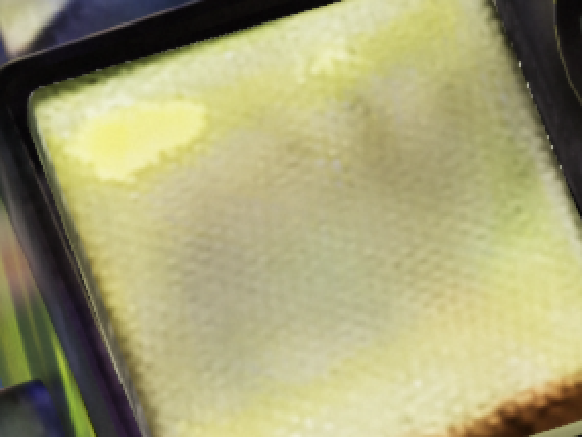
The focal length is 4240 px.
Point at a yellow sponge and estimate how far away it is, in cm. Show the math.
Pixel: (327, 239)
Edge pixels: (104, 335), (561, 170)
Span in the image = √((561 − 104)² + (335 − 170)²) = 486 px
Physical span ≈ 7.1 cm
Depth = focal length × physical span / span in the image = 4240 × 7.1 / 486 = 61.9 cm
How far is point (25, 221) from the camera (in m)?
0.611
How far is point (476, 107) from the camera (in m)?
0.617
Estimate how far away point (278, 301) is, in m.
0.603
